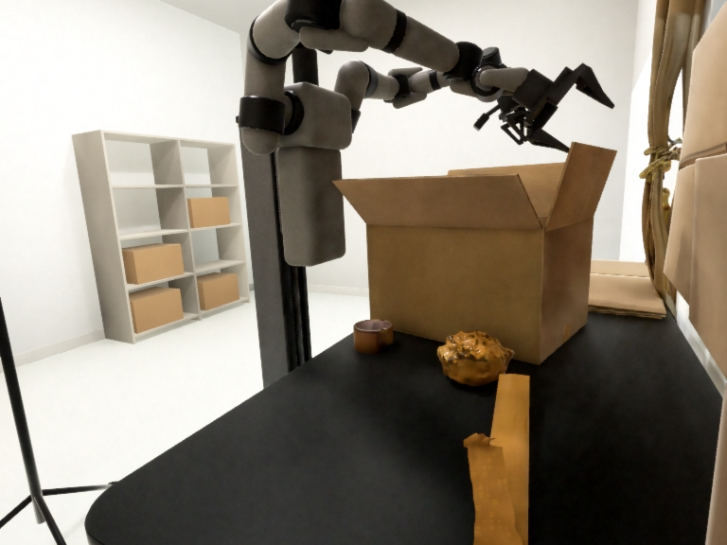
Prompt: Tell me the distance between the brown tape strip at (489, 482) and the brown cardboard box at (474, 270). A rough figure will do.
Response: 19 inches

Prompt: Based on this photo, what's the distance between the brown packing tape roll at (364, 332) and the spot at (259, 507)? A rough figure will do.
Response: 17 inches

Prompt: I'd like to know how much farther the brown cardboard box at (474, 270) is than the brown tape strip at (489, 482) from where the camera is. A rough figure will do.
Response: 17 inches

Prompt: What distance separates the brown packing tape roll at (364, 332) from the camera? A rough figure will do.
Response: 34 inches

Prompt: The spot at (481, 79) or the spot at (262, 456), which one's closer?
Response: the spot at (262, 456)

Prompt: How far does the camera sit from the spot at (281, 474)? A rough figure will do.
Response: 20 inches

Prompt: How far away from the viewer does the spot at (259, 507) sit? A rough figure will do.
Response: 18 inches

